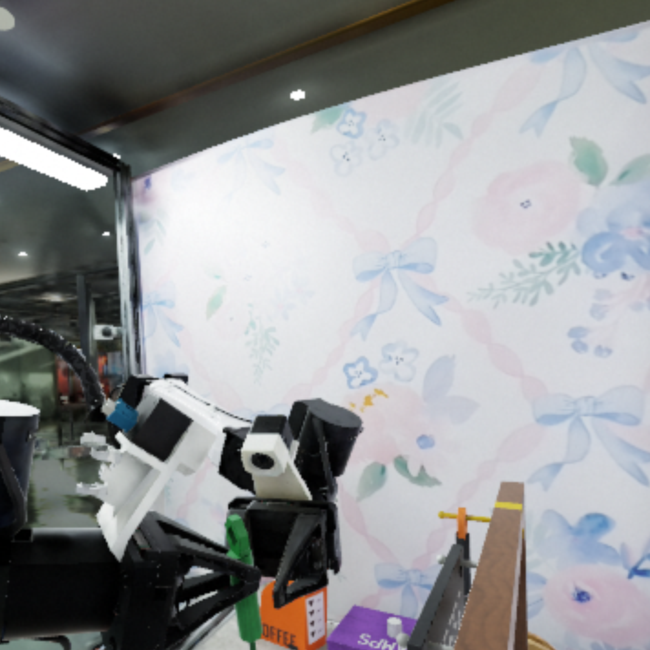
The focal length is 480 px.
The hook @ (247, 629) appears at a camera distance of 30.3 centimeters.
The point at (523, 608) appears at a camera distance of 47.1 centimeters.
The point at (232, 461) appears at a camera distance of 52.6 centimeters.
